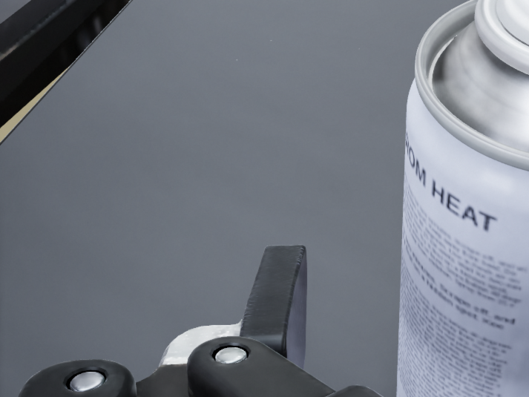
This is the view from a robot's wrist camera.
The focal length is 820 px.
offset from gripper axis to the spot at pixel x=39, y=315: left by 0.140 m, then down by 0.062 m
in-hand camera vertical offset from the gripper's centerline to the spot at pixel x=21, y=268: down by 0.054 m
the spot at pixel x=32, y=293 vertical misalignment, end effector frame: down by 0.058 m
